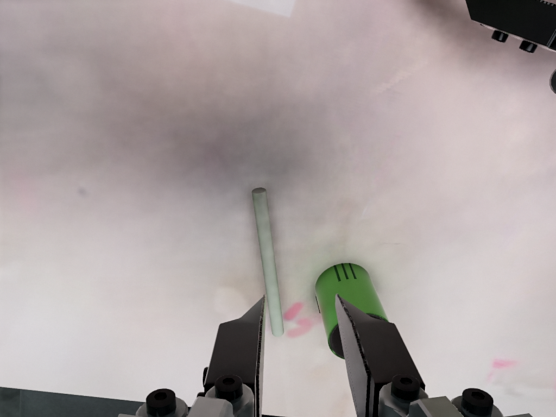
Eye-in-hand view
What's the lateral misalignment of point (510, 7) relative to the jaws?
A) right 7 centimetres
B) left 7 centimetres
Answer:
A)
depth from camera for the pale grey-green stick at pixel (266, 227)
A) 47 centimetres
B) 25 centimetres
Answer:
B)
What two moves in the plane at right angles to the fingers would put the TCP in line with point (496, 14)?
A) right 6 centimetres, then up 9 centimetres
B) right 6 centimetres, then down 9 centimetres
C) left 6 centimetres, then up 9 centimetres
D) left 6 centimetres, then down 9 centimetres
Answer:
A)
what depth is point (510, 7) at
A) 27 centimetres
B) 15 centimetres
C) 8 centimetres
Answer:
B)
Are my finger tips less than 22 centimetres off from point (336, 345)?
A) No
B) Yes
Answer:
B)
Should the end effector go left or right so it's aligned with the pale grey-green stick?
A) right
B) left
Answer:
B)
According to the camera on the gripper, do we move up or down to point at point (510, 7)?
A) up
B) down
Answer:
A)
